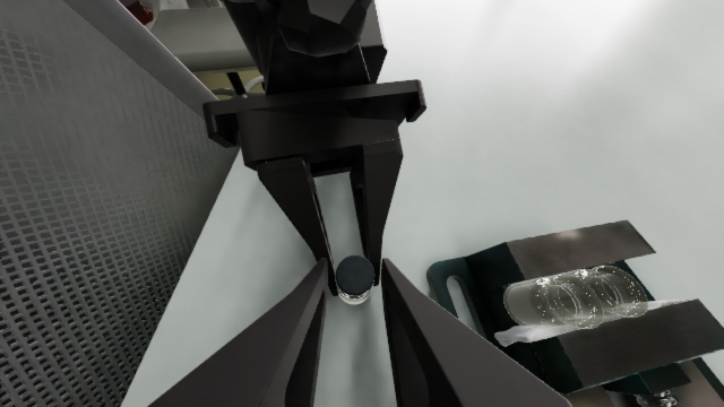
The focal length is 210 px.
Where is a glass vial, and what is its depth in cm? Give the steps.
Position in the image: (575, 297)
Edges: (552, 325), (555, 276)
Apparent size = sqrt((555 - 552)^2 + (325 - 276)^2) = 49 px
Actual size ≈ 2.1 cm
Distance from the camera = focal length * actual size / apparent size = 210 * 2.1 / 49 = 9.0 cm
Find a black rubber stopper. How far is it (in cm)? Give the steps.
Position in the image: (356, 279)
Edges: (355, 255), (355, 295)
Apparent size = 295 - 255 = 40 px
Actual size ≈ 1.8 cm
Distance from the camera = focal length * actual size / apparent size = 210 * 1.8 / 40 = 9.4 cm
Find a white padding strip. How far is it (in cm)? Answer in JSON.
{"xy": [528, 332], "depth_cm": 8.7}
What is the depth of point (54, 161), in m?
0.109
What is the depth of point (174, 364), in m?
0.113
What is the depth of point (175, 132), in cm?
15.6
